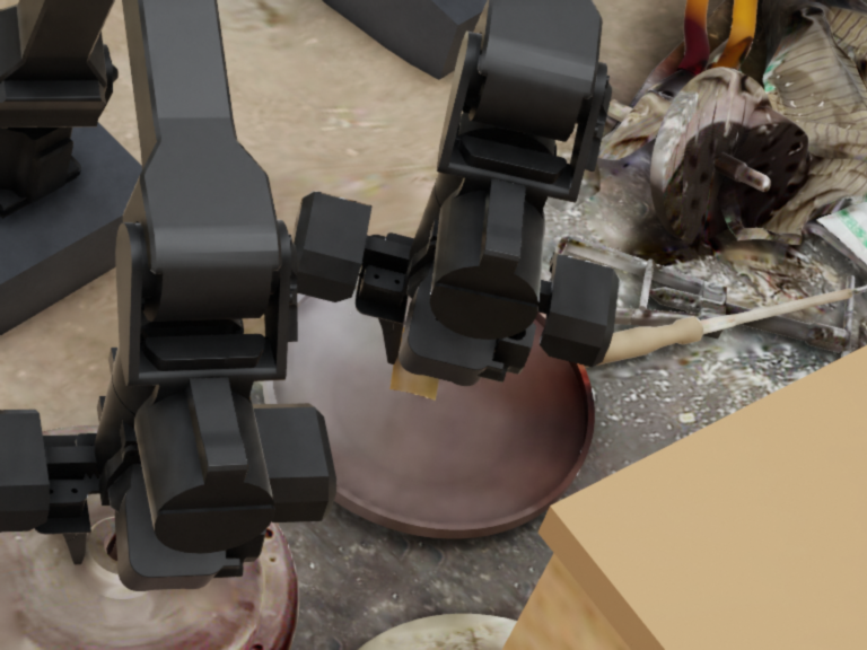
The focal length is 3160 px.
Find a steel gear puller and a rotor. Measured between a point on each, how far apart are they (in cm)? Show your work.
Steel gear puller: at (702, 291), depth ≈ 201.0 cm
Rotor: at (691, 198), depth ≈ 202.8 cm
Offset in the image plane ≈ 6.1 cm
Depth offset = 202.8 − 201.0 = 1.8 cm
Distance = √(offset in the image plane² + depth offset²) = √(6.1² + 1.8²) = 6.4 cm
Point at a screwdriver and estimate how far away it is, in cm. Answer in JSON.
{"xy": [693, 328], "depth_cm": 197.7}
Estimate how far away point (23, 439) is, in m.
1.57
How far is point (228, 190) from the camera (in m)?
1.47
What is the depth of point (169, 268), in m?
1.44
